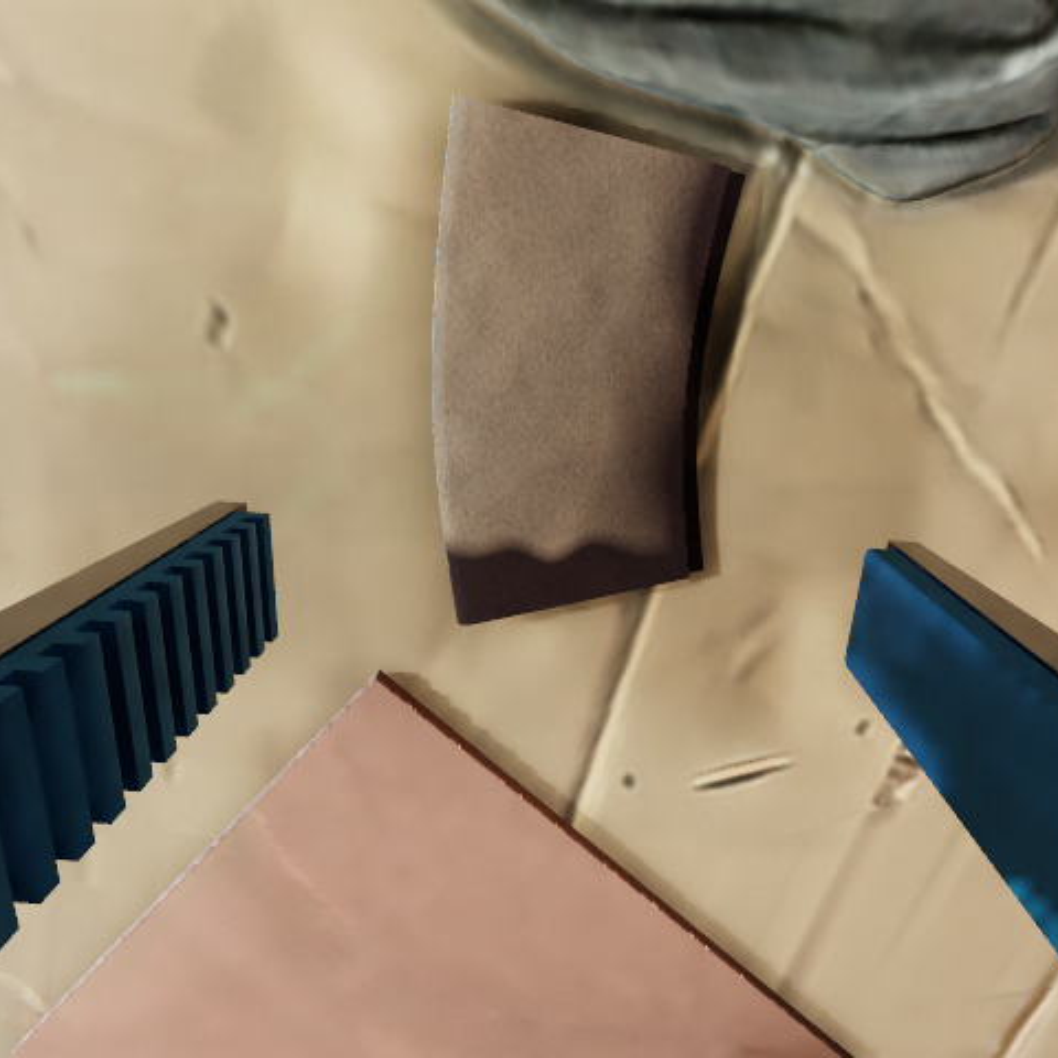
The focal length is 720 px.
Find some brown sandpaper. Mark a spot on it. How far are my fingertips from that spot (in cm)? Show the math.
Where the fingertips would meet: at (561, 589), depth ≈ 8.9 cm
Brown sandpaper: at (591, 234), depth ≈ 11.5 cm
Forward = object depth - fingertip depth = 11.5 - 8.9 = 2.6 cm
Right of the fingertips ≈ 0.5 cm
Down from the fingertips ≈ -5.5 cm
Straight-line distance = √(forward² + right² + down²) = √(2.6² + 0.5² + (-5.5)²) = 6.1 cm
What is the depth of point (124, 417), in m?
0.132
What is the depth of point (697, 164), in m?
0.113
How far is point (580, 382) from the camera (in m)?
0.122
